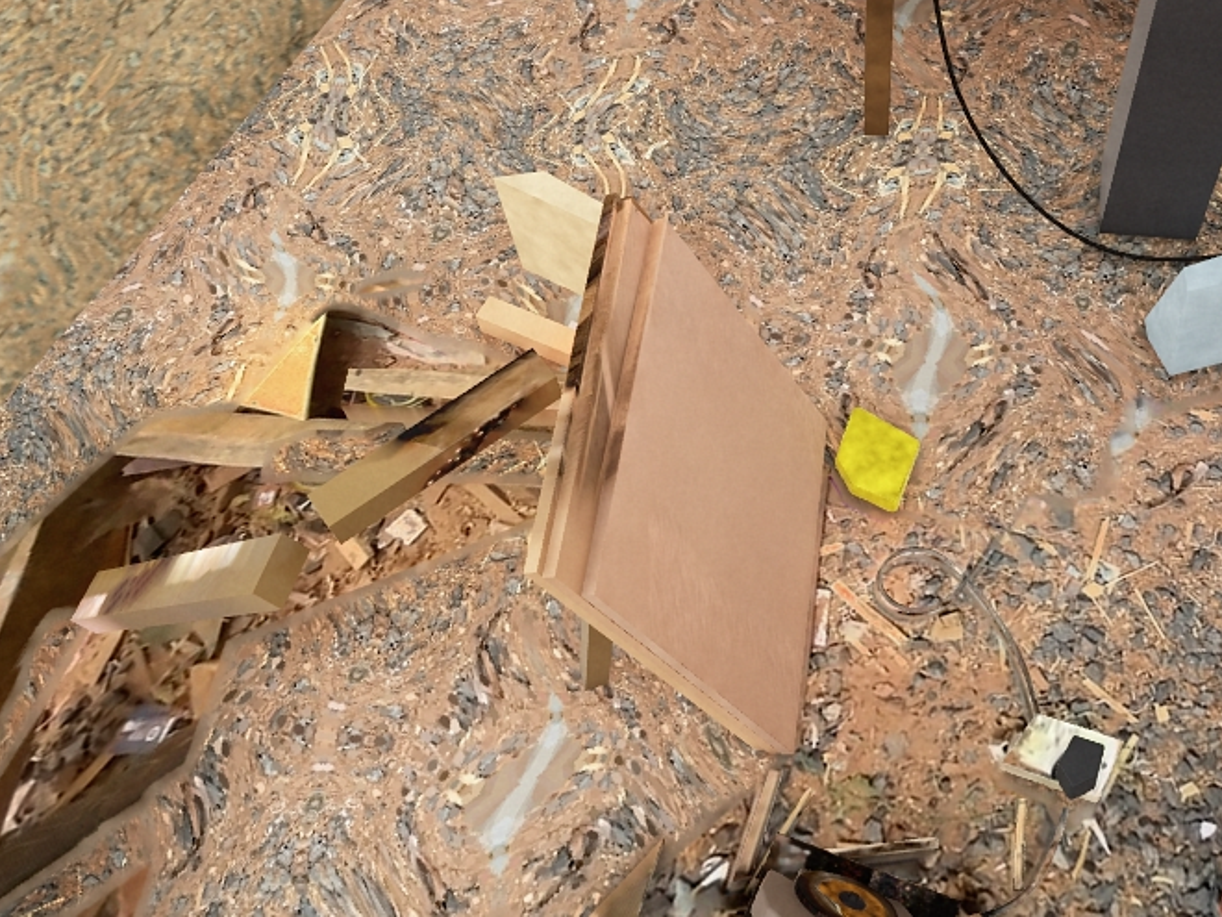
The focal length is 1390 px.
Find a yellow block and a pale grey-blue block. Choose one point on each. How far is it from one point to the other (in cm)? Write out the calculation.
Yellow block: at (869, 451), depth ≈ 191.1 cm
Pale grey-blue block: at (1211, 321), depth ≈ 187.8 cm
Gap in the image plane ≈ 49.2 cm
Depth gap = 191.1 - 187.8 = 3.3 cm
Distance = √(gap in the image plane² + depth gap²) = √(49.2² + 3.3²) = 49.3 cm
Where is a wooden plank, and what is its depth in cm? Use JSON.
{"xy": [500, 315], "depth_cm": 208.8}
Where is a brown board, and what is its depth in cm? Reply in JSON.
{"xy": [573, 540], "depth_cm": 140.2}
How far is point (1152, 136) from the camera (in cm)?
190.5
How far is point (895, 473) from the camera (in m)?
1.890
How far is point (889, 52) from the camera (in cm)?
209.0
